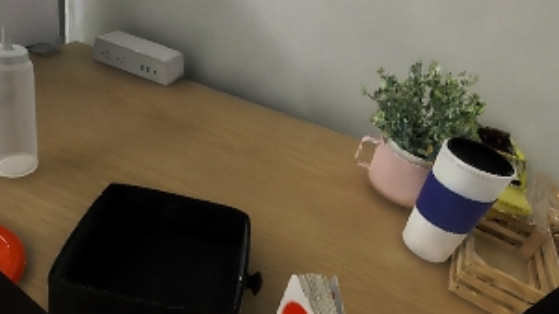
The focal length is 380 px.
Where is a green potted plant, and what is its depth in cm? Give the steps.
Location: (422, 142)
Edge pixels: (379, 127), (475, 93)
Size in the image = sqrt((475 - 379)**2 + (127 - 93)**2) = 102 px
True size ~ 16.3 cm
Depth = focal length * true size / size in the image = 380 * 16.3 / 102 = 60.7 cm
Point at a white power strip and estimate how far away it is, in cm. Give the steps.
Location: (138, 51)
Edge pixels: (94, 40), (183, 72)
Size in the image = sqrt((183 - 94)**2 + (72 - 40)**2) = 95 px
True size ~ 19.9 cm
Depth = focal length * true size / size in the image = 380 * 19.9 / 95 = 79.6 cm
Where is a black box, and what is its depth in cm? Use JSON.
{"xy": [175, 249], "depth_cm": 43.7}
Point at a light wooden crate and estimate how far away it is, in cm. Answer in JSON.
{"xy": [494, 275], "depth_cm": 46.2}
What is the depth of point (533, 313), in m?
0.049
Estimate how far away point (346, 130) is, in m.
0.856
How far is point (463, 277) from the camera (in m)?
0.482
